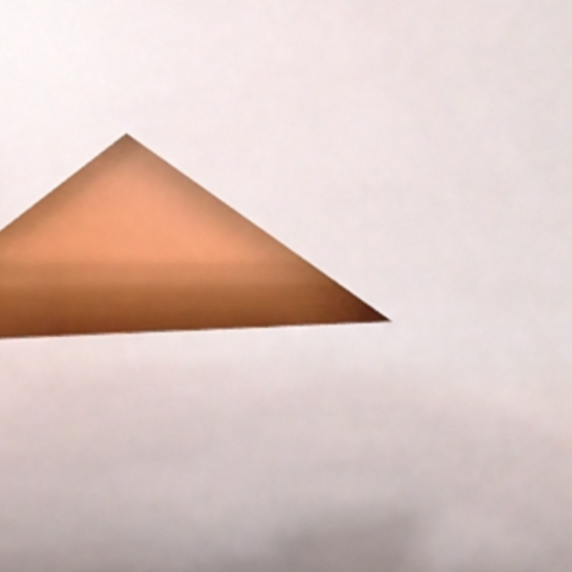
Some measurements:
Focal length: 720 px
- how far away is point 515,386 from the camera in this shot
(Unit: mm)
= 97
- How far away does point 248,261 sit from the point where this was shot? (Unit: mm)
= 104
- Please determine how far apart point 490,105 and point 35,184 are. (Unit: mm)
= 48
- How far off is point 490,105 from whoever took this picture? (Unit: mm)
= 80
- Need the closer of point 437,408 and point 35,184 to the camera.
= point 35,184
